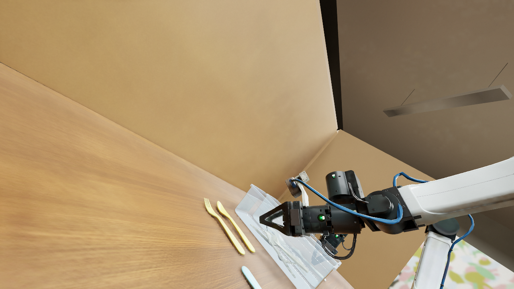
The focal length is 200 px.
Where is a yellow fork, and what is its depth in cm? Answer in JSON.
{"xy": [235, 240], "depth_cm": 41.2}
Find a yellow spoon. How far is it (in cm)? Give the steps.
Location: (244, 237)
Edges: (216, 203), (253, 252)
Size in the image = sqrt((253 - 216)**2 + (252 - 203)**2) = 61 px
True size ~ 15.4 cm
Distance = focal length * true size / size in the image = 200 * 15.4 / 61 = 50.5 cm
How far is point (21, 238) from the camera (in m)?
0.149
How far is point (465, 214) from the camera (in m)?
0.306
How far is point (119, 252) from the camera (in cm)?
20.1
